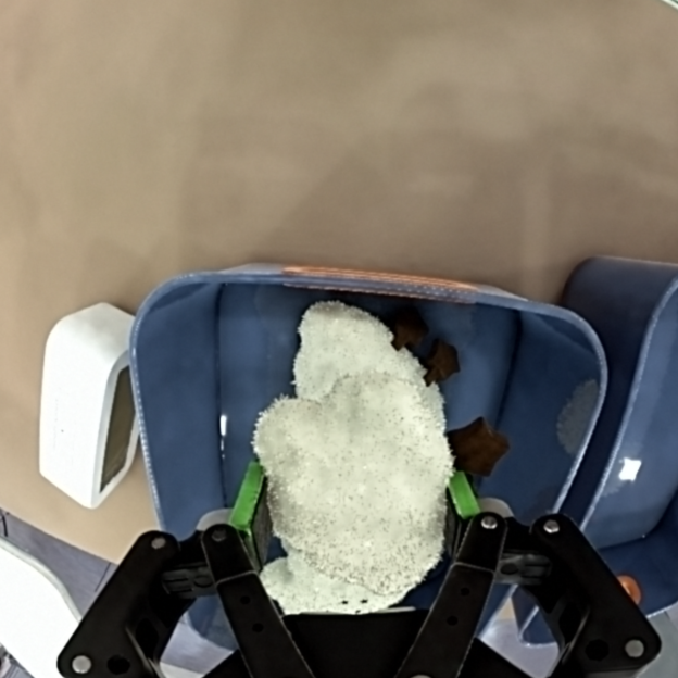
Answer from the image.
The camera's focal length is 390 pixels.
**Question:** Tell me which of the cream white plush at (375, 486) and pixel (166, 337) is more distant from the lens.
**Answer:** pixel (166, 337)

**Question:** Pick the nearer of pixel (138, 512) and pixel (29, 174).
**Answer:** pixel (29, 174)

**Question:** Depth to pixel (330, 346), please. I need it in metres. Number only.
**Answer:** 0.195

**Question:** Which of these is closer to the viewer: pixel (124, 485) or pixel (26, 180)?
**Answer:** pixel (26, 180)

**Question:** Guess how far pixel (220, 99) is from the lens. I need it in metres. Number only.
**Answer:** 0.194

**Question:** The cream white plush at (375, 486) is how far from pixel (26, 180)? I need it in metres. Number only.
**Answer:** 0.314

